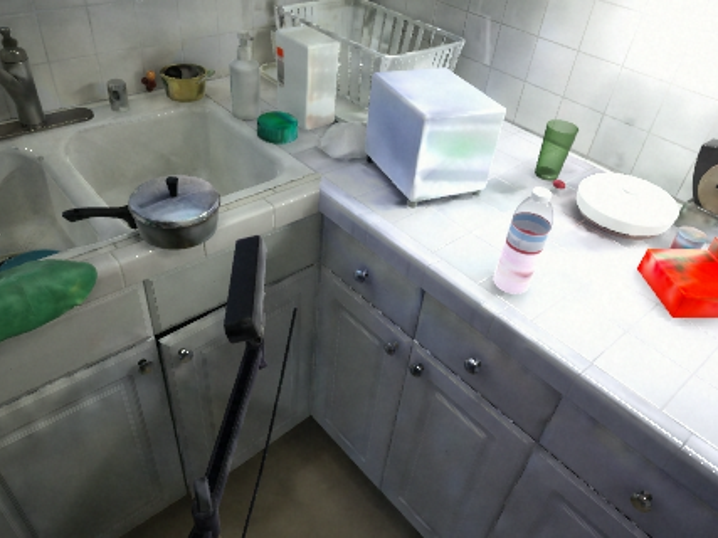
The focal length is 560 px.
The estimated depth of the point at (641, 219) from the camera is 110.3 cm.
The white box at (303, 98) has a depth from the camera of 133.2 cm.
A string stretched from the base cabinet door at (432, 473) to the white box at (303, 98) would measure 93.1 cm.
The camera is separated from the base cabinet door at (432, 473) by 129.5 cm.
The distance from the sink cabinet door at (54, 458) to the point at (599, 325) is 104.9 cm.
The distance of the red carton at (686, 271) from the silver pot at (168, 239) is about 90.4 cm.
